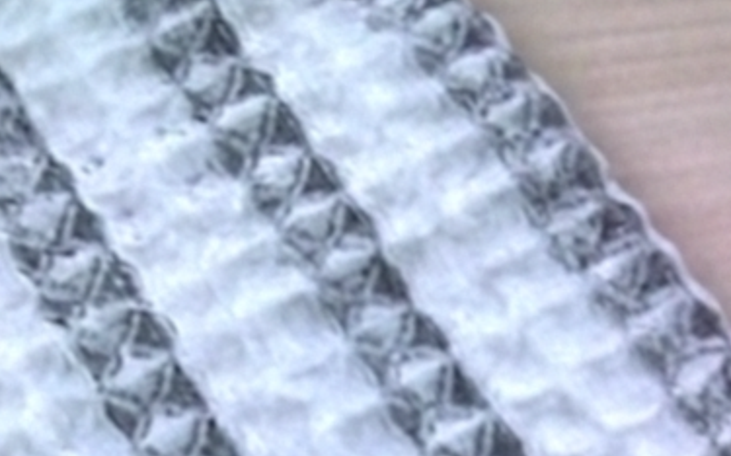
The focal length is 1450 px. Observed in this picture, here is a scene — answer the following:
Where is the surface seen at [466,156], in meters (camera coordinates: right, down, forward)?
(0.016, -0.011, 0.228)

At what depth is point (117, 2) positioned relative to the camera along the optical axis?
23.8 cm

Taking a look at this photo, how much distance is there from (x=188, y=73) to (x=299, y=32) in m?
0.02

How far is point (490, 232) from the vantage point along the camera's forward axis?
8.85 inches

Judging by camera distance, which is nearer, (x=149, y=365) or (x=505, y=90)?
(x=149, y=365)

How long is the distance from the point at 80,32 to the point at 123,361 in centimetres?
5.7

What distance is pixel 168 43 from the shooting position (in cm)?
23.4

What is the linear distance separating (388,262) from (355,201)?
0.01m

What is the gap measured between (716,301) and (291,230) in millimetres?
65

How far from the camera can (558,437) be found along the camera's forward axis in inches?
8.31

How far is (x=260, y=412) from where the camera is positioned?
0.21 m

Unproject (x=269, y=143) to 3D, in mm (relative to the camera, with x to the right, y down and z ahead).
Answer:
(-15, -13, 230)

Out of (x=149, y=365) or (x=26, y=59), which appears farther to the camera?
(x=26, y=59)

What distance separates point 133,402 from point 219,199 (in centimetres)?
3.5

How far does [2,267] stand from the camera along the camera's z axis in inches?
8.65

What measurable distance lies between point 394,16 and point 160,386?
0.07 metres

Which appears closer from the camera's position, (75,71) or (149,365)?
(149,365)

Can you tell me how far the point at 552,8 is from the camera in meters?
0.25

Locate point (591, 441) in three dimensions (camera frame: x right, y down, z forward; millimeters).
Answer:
(33, 31, 210)

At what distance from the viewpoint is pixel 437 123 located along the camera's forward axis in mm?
232

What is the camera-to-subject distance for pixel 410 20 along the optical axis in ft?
0.78
